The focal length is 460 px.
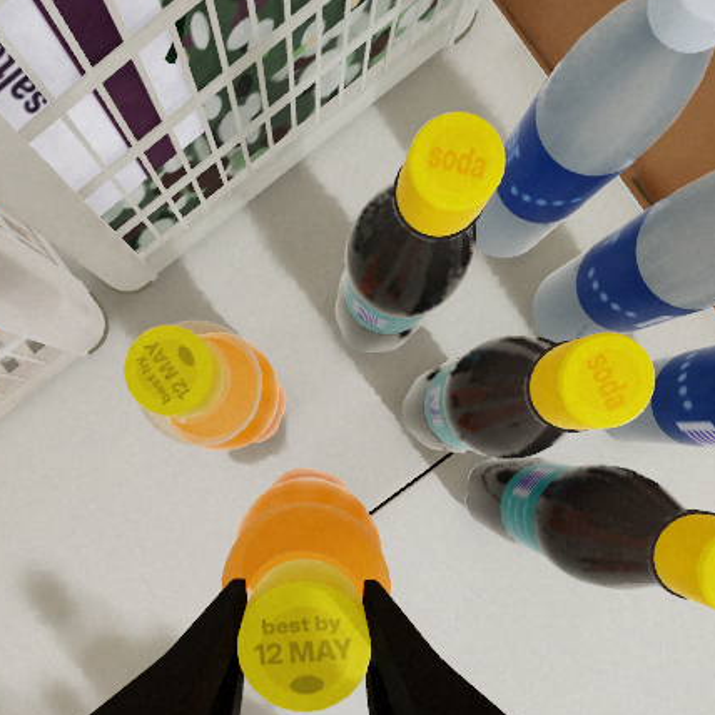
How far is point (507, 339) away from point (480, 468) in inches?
4.96

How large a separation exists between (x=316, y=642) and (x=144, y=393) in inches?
3.48

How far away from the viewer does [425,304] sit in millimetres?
202

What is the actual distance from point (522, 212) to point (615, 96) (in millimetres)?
75

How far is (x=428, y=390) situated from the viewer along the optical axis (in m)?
0.25

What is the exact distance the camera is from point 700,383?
0.25m

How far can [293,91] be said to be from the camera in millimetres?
278

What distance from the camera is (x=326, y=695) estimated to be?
7.9cm

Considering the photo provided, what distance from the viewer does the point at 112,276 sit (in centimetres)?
27.9

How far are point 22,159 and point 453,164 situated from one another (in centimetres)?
15.7

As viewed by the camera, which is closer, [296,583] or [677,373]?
[296,583]

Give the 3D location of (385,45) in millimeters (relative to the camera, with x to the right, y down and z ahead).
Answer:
(10, -182, 339)

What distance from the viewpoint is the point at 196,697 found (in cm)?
5.3

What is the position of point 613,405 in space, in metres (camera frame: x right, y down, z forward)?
(0.071, 0.017, 0.141)

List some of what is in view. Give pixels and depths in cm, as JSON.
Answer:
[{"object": "dark soda bottle", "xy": [510, 502], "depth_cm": 23.6}]

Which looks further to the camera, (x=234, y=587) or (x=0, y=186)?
(x=0, y=186)

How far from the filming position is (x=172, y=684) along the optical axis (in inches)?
2.06

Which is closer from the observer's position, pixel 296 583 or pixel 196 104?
pixel 296 583
